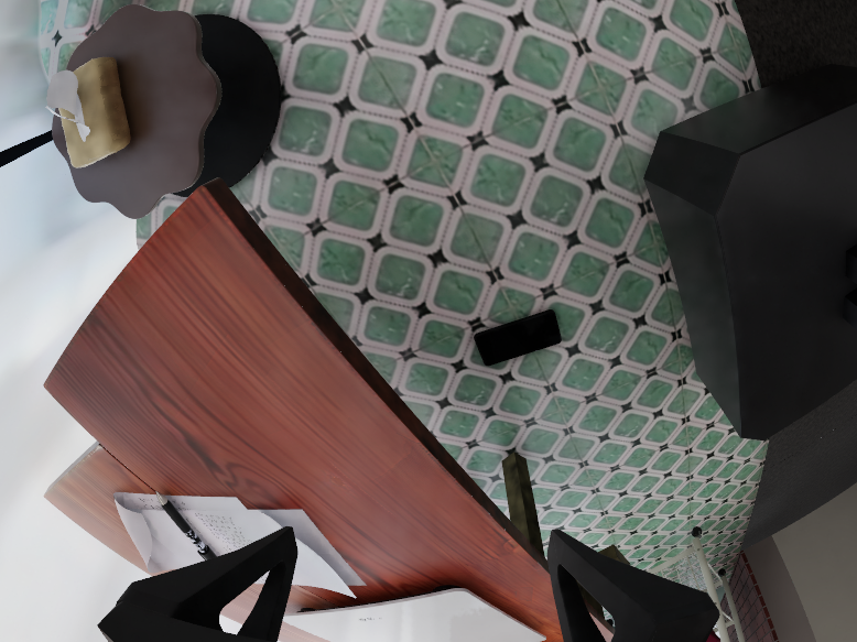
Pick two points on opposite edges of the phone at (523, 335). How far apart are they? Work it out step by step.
Real span ≈ 16.2 cm
Edge pixels: (479, 350), (558, 325)
Span in pixels = √((558 − 479)² + (350 − 325)²) = 83 px
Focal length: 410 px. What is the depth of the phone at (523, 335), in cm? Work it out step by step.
Depth = focal length × real span ÷ span in pixels = 410 × 16.2 ÷ 83 = 80.0 cm
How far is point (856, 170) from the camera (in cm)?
32.8
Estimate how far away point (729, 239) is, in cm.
41.7
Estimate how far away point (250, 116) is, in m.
0.530
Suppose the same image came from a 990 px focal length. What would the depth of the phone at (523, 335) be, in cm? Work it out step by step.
Depth = focal length × real span ÷ span in pixels = 990 × 16.2 ÷ 83 = 193.2 cm
